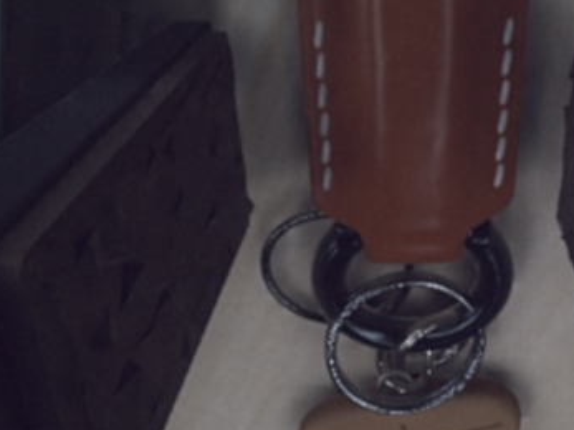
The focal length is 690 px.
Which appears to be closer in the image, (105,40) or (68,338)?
(68,338)

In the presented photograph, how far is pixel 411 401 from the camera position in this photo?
0.103 meters

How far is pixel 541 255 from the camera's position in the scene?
96 mm

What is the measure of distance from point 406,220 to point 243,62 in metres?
0.029

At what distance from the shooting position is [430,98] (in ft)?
0.241

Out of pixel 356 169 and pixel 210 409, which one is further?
pixel 210 409

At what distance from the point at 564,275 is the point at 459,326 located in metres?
0.018

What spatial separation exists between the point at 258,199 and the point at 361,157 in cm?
2.3

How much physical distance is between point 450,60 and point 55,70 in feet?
0.129

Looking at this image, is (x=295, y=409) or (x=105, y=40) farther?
(x=295, y=409)

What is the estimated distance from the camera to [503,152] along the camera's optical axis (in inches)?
3.16

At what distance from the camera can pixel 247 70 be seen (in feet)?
0.293

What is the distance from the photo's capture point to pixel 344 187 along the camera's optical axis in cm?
8.4

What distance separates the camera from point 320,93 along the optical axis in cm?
7.9

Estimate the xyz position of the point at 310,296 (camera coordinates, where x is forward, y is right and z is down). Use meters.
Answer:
(0.106, 0.004, 0.012)

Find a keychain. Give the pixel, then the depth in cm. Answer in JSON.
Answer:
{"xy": [417, 138], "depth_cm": 7.6}

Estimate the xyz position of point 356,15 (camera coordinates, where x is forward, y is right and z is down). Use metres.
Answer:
(0.072, 0.007, -0.021)

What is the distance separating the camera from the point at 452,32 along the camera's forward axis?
0.070 metres
